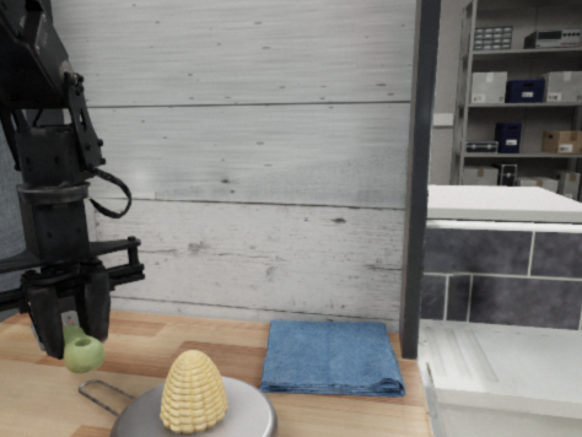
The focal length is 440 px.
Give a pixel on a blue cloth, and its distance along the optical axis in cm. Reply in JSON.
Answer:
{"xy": [292, 359], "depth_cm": 35.2}

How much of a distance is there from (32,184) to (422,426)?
28.2cm

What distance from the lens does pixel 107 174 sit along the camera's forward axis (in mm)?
285

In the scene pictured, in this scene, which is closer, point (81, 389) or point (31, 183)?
point (31, 183)

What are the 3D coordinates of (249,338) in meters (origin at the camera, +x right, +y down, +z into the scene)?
(-0.038, 0.109, 0.401)

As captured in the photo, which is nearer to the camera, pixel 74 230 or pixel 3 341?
pixel 74 230

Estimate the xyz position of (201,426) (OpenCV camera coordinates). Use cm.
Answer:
(-4.7, 11.0, 23.1)

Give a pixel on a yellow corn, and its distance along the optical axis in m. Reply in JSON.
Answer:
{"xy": [189, 383], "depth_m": 0.231}

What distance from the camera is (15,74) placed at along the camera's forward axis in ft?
0.739

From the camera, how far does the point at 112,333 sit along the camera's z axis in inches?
16.13

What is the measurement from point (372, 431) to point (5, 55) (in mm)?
294

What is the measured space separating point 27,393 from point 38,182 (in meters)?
0.167

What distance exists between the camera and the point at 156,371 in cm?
34.6

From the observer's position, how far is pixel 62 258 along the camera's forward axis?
266 millimetres

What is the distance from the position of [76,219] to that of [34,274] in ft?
0.138

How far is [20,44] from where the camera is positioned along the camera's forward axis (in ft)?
0.687

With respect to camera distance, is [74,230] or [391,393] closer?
[74,230]

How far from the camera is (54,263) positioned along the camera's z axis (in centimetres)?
26.5

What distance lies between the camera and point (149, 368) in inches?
13.75
